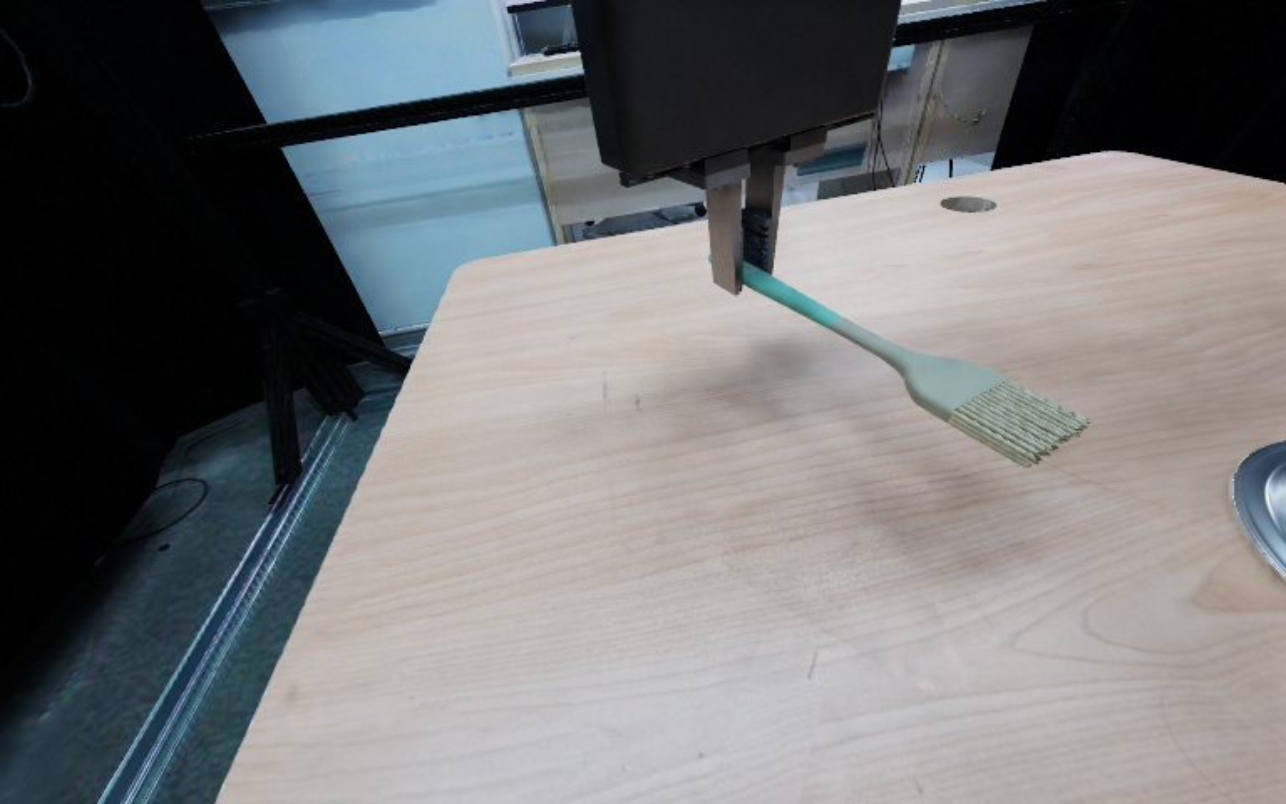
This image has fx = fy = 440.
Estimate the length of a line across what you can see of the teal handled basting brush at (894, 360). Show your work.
Physical size ~ 15.5 cm
Endpoints: (743, 283), (1059, 445)
Size in pixels = sqrt((1059 - 743)**2 + (445 - 283)**2) = 355 px
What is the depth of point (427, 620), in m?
0.19
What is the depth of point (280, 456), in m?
1.07
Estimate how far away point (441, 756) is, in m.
0.15
